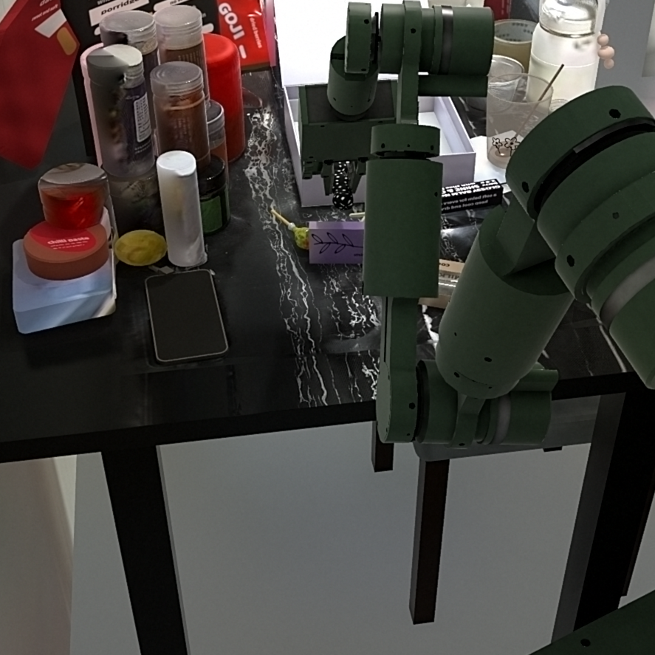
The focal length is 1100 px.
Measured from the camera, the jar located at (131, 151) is 1.3 metres away.
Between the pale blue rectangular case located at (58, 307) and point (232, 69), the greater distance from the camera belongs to point (232, 69).
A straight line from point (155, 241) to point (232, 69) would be 0.3 metres long.
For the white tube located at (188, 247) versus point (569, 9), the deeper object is point (569, 9).
